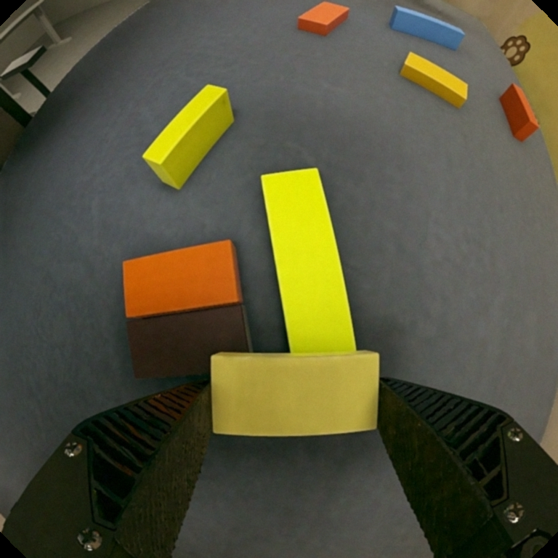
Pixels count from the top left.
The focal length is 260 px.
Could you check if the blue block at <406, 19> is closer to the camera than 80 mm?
No
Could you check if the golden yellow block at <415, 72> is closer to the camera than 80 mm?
No
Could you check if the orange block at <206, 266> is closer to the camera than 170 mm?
Yes
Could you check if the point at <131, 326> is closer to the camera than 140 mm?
Yes
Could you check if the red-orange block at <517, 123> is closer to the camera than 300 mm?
Yes
